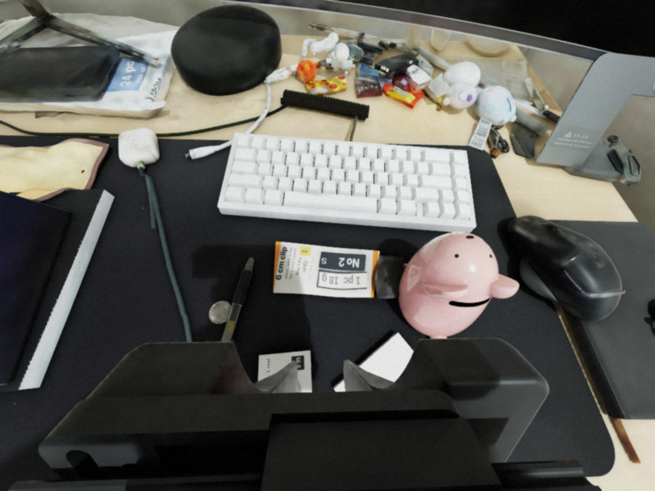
[request] Depth reading at the white keyboard @ (x=307, y=178) (cm)? Tell me briefly.
[reply] I'd say 29.6 centimetres.
[request] Measure the straight-line distance from point (x=573, y=410) to the black pen @ (x=244, y=279). Give it in cm. Tell me briefly.
[reply] Best guess: 35.1 centimetres.
[request] Depth reading at the pink piggy bank @ (x=451, y=289) (cm)? Tell me briefly.
[reply] Depth: 17.1 centimetres.
